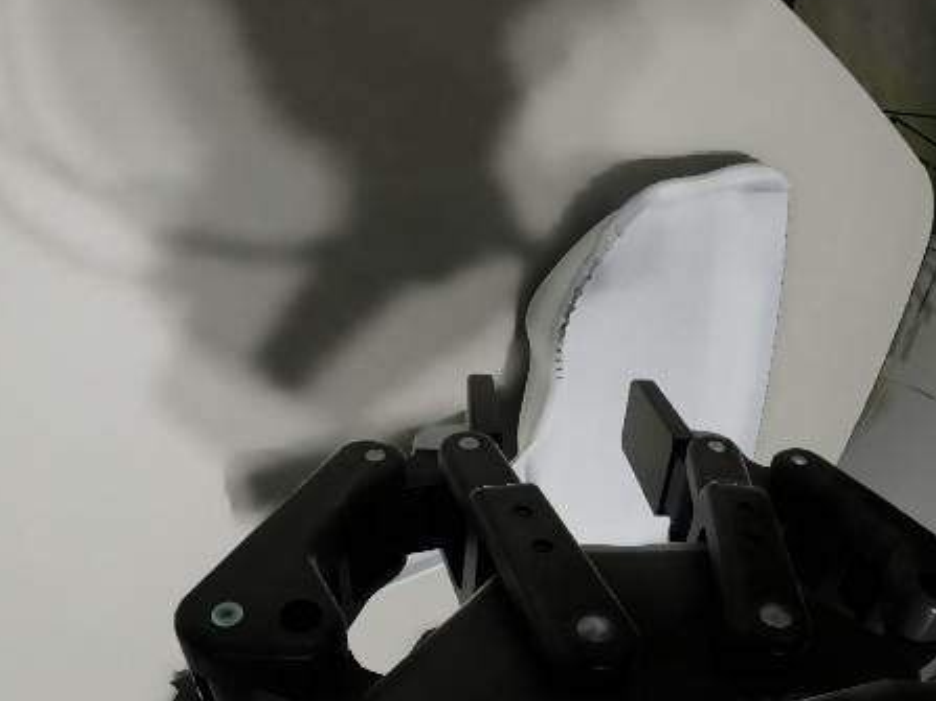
Euclidean distance to the spot at pixel (x=587, y=344) from fingertips	0.127 metres
